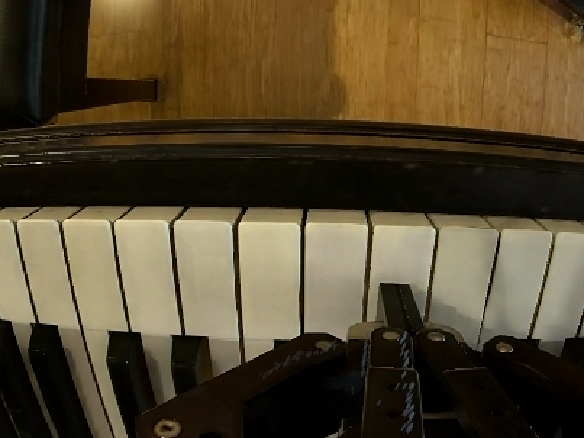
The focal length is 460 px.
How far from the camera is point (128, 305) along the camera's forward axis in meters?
0.176

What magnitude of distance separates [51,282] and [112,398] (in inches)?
2.39

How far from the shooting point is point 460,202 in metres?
0.173

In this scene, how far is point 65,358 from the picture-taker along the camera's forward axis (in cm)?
19.3

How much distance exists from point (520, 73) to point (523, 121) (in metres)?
0.100

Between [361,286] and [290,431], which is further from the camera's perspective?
[361,286]

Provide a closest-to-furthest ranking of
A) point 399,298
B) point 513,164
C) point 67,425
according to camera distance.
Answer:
point 399,298, point 513,164, point 67,425

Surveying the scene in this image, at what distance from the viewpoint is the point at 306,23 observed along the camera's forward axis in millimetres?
838

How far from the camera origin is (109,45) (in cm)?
87.2

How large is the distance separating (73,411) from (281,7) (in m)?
0.812

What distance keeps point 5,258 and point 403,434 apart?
17.6 cm

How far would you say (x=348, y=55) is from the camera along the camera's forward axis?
0.849 metres

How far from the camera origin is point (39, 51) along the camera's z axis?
1.393ft

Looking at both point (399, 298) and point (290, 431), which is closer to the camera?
point (290, 431)

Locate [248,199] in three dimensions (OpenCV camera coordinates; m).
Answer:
(-0.017, -0.008, 0.179)

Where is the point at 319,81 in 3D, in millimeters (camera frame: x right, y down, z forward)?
(49, -264, 867)

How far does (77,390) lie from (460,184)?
7.60 inches

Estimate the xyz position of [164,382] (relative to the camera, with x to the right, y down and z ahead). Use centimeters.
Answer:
(-5.6, 6.9, 18.7)

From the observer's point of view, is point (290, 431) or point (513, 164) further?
point (513, 164)

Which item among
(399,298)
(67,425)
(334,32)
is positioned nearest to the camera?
(399,298)

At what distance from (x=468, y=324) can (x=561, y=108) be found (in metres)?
0.874

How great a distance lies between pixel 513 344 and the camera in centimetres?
11.4

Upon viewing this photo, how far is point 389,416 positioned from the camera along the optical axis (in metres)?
0.081
